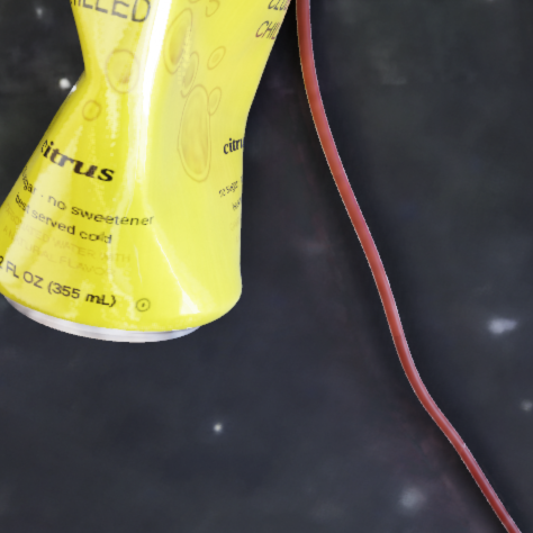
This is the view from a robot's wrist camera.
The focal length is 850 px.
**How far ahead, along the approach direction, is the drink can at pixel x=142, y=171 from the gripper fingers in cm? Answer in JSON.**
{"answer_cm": 6.1}

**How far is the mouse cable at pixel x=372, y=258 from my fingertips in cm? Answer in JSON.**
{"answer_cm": 12.3}

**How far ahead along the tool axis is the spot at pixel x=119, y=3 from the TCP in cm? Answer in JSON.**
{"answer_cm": 6.9}

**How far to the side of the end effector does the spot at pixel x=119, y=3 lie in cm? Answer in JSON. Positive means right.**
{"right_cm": -3.5}

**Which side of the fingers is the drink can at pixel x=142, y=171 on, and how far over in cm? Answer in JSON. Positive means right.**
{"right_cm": -3.4}

